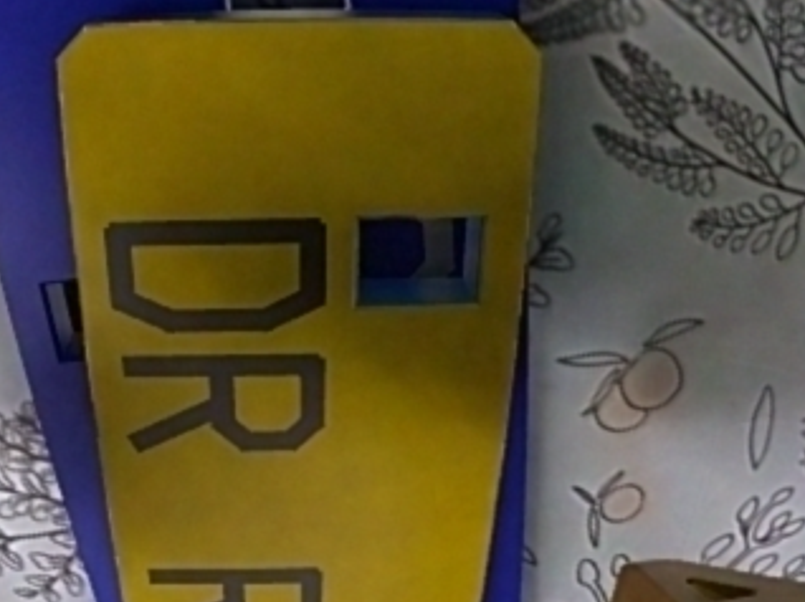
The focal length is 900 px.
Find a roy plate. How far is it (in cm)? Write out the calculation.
Location: (226, 307)
Opposite edges: (96, 419), (508, 419)
Apparent size = 508 − 96 = 412 px
True size ≈ 4.5 cm
Depth = focal length × true size ÷ apparent size = 900 × 4.5 ÷ 412 = 9.8 cm
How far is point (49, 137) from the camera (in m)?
0.09
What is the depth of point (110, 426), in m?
0.10
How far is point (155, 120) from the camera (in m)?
0.08
